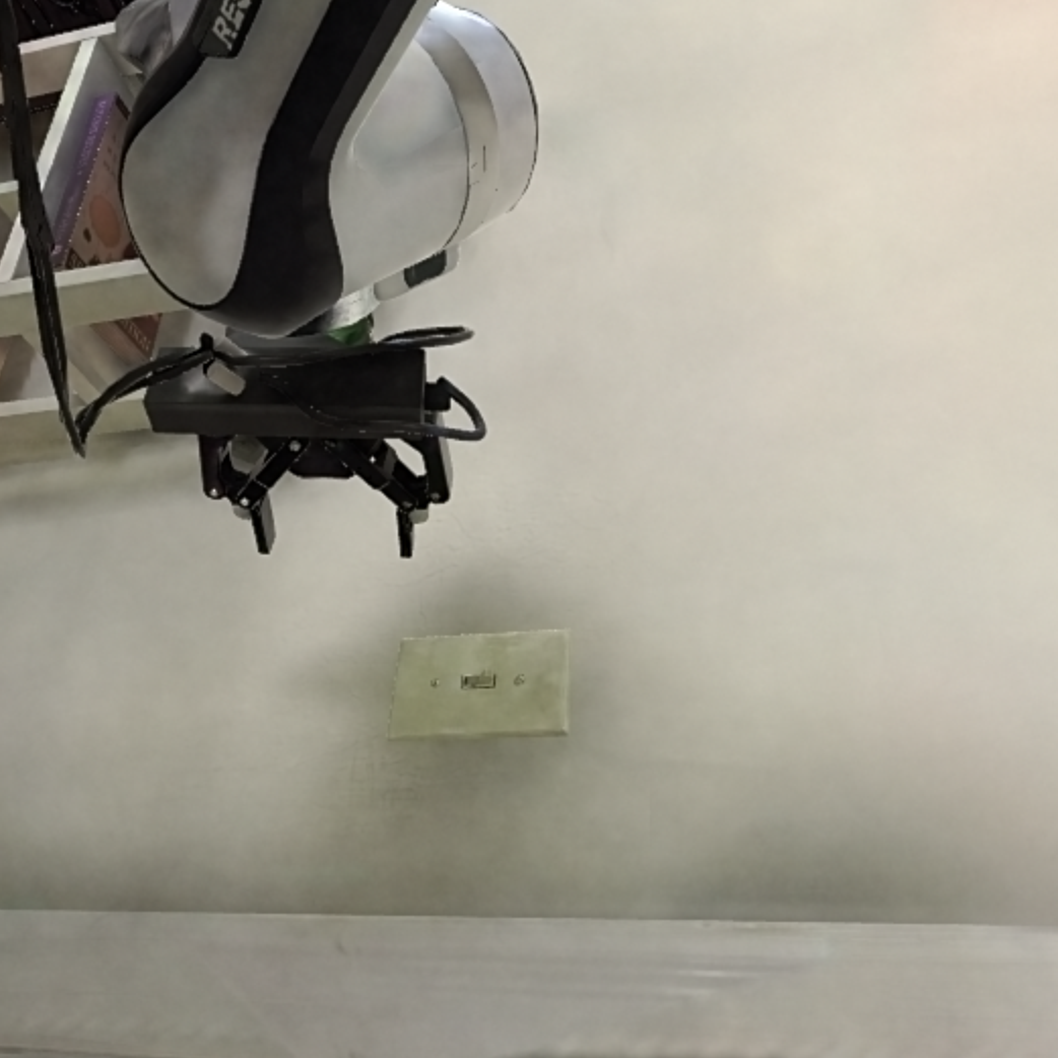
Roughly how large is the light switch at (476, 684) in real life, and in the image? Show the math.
True size: about 12.4 cm
Edges: (394, 687), (570, 682)
Apparent size = sqrt((570 - 394)^2 + (687 - 682)^2) = 176 px
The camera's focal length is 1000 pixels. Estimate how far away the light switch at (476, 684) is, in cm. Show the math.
Distance = focal length * true size / apparent size = 1000 * 12.4 / 176 = 70.5 cm
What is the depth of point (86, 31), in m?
0.931
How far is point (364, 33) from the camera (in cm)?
28.5
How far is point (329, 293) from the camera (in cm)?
37.7
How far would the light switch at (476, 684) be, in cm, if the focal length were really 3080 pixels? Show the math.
Distance = focal length * true size / apparent size = 3080 * 12.4 / 176 = 217.0 cm
